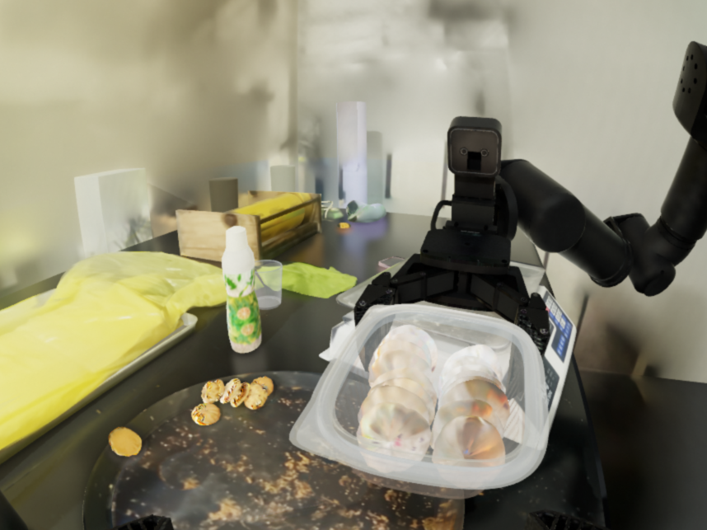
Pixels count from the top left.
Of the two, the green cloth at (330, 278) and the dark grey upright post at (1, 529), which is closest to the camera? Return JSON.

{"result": "dark grey upright post"}

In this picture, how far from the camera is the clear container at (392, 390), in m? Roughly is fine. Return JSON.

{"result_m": 0.19}

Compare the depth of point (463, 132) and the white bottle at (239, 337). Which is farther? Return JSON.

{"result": "white bottle at (239, 337)"}

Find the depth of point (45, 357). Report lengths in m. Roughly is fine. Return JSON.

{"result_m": 0.46}

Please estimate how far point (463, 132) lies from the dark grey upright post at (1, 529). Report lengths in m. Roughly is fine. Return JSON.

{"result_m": 0.56}

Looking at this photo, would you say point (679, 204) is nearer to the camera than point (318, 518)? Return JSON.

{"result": false}

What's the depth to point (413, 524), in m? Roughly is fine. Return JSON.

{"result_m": 0.31}

